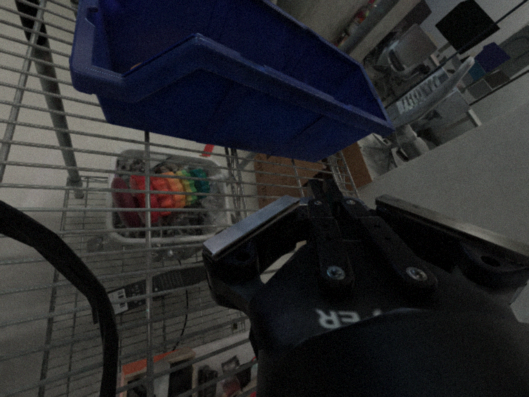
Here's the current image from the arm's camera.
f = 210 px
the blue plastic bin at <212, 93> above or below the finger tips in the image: above
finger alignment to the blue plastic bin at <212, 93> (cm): left: 9.6, then up: 6.8
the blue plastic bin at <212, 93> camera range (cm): 20.1
